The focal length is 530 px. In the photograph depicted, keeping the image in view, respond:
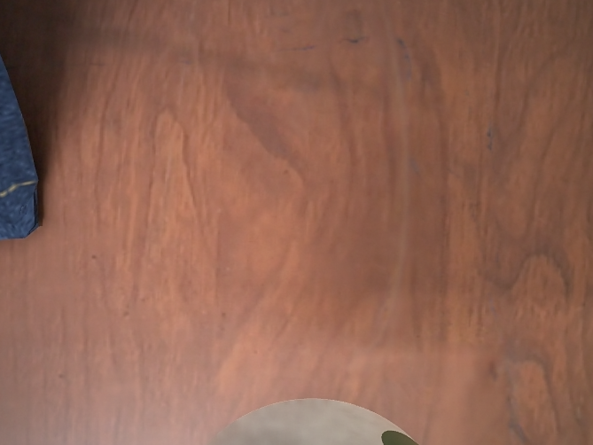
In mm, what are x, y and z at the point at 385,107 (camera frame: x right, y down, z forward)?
(28, -36, 167)

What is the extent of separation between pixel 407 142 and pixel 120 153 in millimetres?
91

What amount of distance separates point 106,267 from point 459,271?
112 millimetres

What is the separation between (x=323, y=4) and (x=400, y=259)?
84mm

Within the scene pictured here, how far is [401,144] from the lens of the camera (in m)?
0.167

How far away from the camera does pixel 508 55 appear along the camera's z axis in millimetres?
165

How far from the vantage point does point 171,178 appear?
6.63 inches

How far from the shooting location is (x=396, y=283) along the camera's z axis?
16.8 cm

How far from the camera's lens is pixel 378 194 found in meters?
0.167

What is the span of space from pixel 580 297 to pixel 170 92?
0.145 m

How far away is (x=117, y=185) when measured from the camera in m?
0.169

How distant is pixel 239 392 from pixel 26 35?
132 millimetres

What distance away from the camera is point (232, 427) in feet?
0.310

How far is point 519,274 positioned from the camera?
0.167 m

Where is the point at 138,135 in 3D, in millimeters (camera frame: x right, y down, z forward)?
(-50, -28, 168)

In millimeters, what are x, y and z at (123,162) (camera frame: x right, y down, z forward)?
(-55, -19, 169)

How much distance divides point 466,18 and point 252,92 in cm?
7.1

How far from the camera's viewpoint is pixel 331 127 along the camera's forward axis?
167 mm
